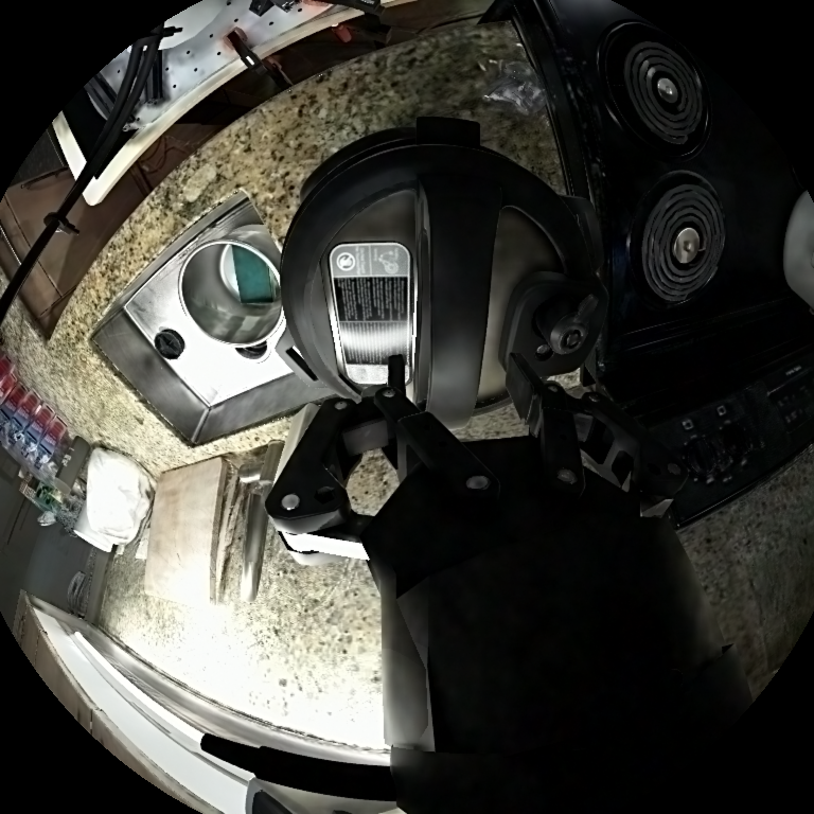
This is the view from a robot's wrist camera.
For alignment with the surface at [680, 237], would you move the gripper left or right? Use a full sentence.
To reach the surface at [680, 237], the hand has to go right.
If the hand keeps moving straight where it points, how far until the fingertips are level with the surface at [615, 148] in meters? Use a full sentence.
The along-axis distance from the fingertips to the surface at [615, 148] works out to 0.182 m.
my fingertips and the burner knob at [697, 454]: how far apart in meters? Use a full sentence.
The separation between the fingertips and the burner knob at [697, 454] measures 0.367 m.
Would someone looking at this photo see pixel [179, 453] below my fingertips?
Yes.
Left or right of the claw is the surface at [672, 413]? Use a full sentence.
Relative to my fingers, the surface at [672, 413] is on my right.
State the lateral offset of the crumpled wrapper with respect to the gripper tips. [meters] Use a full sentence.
The TCP must translate sideways to align with the crumpled wrapper, by 0.107 m to the right.
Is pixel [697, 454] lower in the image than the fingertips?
Yes.
